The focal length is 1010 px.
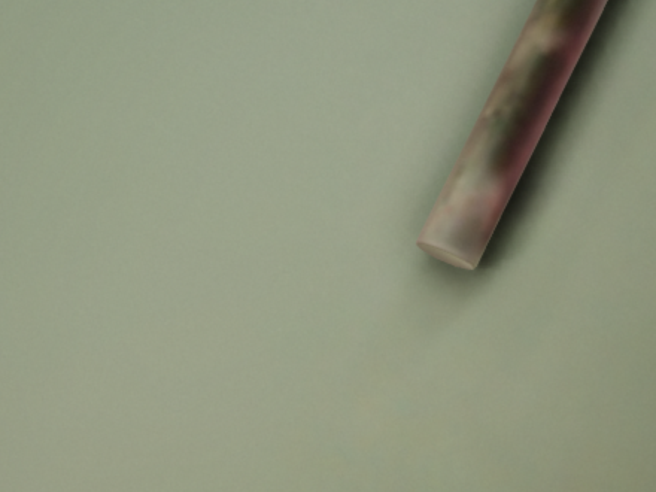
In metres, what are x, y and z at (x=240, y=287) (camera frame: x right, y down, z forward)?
(-0.017, 0.008, 0.199)

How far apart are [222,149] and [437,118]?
0.044 meters

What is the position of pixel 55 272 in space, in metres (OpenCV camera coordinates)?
(-0.056, 0.005, 0.207)

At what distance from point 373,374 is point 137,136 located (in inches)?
2.77

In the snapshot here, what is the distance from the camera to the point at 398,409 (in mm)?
188

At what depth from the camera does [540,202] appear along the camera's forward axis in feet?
0.624

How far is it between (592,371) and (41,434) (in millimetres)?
107

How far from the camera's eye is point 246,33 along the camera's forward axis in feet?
0.688

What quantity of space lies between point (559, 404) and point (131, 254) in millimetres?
89

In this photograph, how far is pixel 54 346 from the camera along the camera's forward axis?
0.670ft

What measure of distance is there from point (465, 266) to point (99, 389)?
77 mm

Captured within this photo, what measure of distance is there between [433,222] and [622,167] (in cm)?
3.8

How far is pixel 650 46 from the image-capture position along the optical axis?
19.2 centimetres

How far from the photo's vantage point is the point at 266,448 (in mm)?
191

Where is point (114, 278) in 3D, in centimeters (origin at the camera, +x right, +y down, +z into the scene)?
(-4.4, 0.7, 20.4)

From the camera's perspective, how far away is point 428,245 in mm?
180

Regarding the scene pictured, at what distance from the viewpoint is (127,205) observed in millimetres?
207

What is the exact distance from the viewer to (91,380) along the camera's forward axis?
0.659 ft
